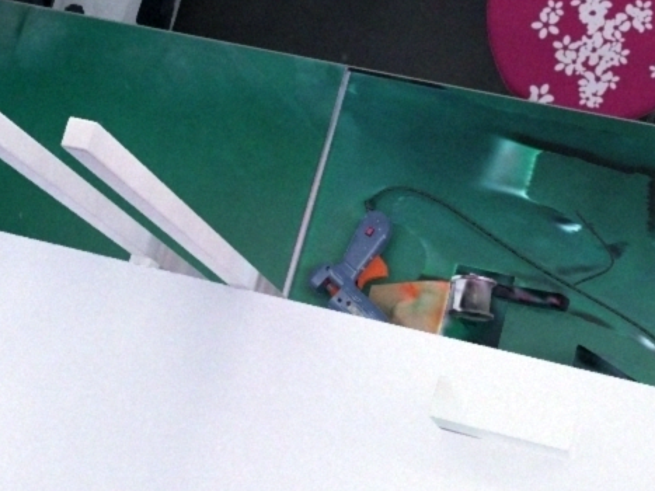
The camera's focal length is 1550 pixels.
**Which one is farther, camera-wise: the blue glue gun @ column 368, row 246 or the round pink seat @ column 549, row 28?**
I'd go with the round pink seat.

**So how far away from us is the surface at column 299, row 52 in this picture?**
The camera is 3.36 m from the surface at column 299, row 52.

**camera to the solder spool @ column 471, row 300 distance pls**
About 2.28 m from the camera.

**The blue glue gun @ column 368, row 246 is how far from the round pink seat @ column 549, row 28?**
Straight line: 0.64 m.

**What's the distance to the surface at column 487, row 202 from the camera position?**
Around 2.37 m.

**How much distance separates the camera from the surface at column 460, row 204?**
2.38 m.

